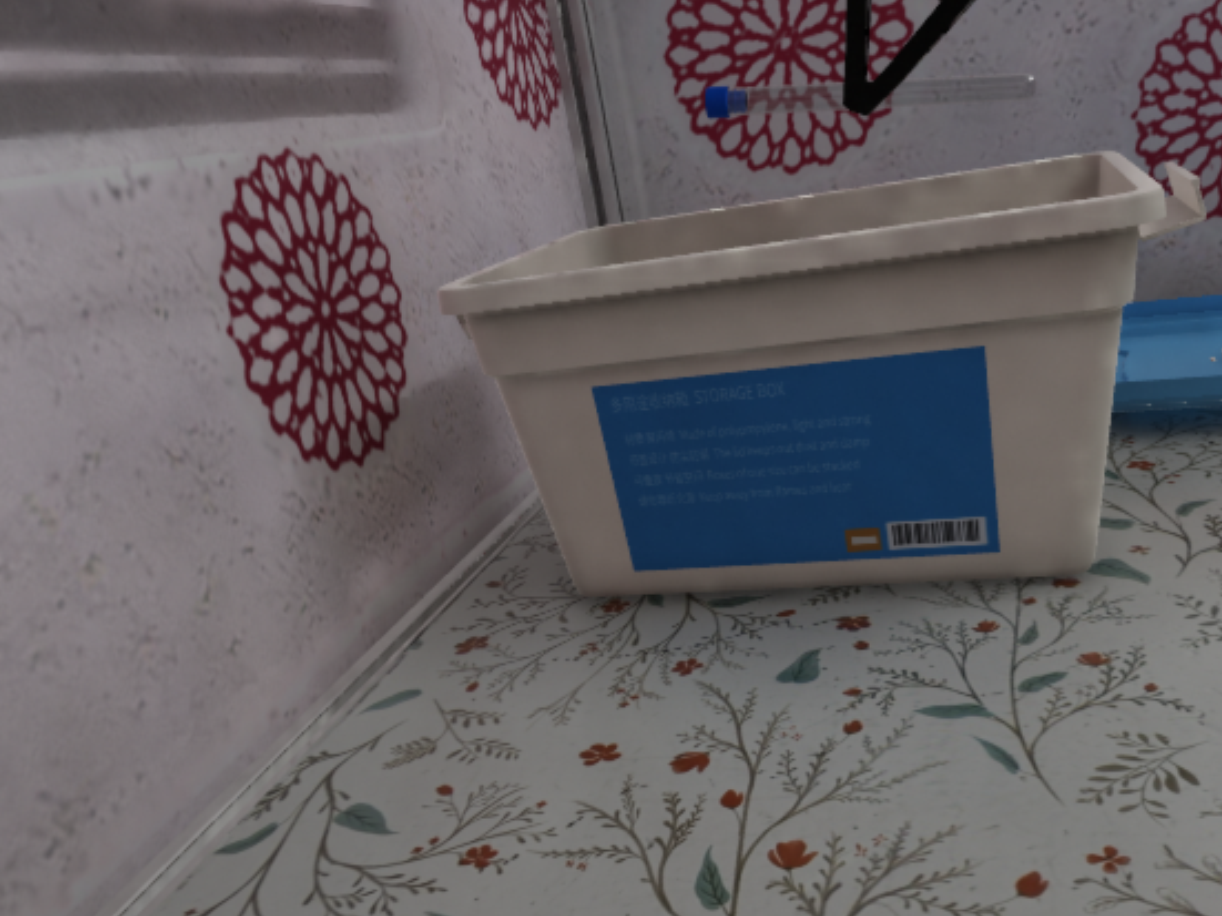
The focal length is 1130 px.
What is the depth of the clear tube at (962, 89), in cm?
52.7
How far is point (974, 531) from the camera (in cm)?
52.8
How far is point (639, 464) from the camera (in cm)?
55.5
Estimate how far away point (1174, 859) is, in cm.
33.9
